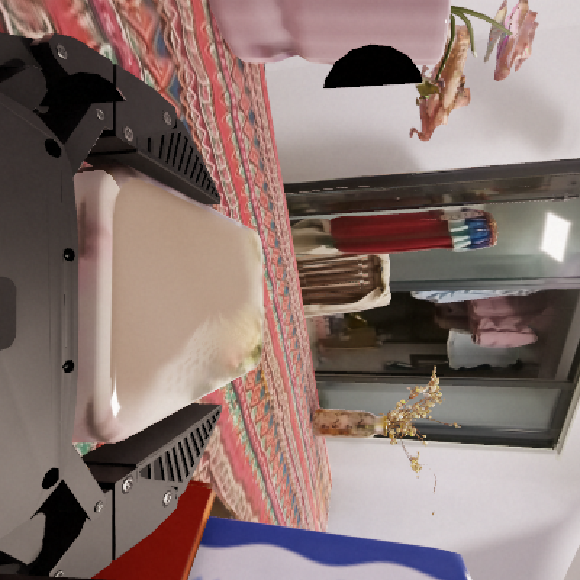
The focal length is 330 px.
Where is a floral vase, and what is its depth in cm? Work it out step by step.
Pixel: (335, 421)
Endpoints: (313, 423), (386, 423)
Size in pixels = 386 - 313 = 73 px
Physical size ≈ 18.7 cm
Depth = focal length * physical size / size in pixels = 330 * 18.7 / 73 = 84.5 cm
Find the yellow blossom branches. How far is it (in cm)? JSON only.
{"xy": [403, 419], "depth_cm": 85.7}
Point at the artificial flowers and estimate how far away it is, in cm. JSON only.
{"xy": [445, 89], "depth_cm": 54.2}
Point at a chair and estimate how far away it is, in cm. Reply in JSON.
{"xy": [370, 273], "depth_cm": 174.9}
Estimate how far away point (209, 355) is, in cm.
17.8
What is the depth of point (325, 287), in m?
1.817
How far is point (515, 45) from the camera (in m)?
0.585
